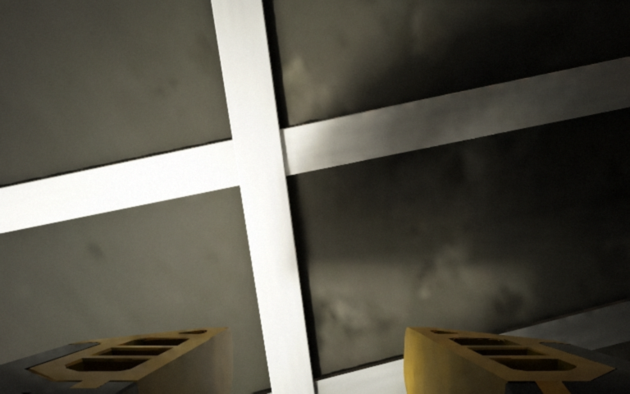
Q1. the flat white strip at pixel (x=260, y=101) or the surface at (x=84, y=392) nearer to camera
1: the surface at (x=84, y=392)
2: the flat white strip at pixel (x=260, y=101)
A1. 1

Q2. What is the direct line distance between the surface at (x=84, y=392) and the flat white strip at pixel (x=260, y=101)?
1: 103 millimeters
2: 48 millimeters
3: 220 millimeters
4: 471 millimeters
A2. 1

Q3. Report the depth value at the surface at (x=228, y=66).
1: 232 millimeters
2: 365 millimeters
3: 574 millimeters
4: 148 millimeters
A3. 4

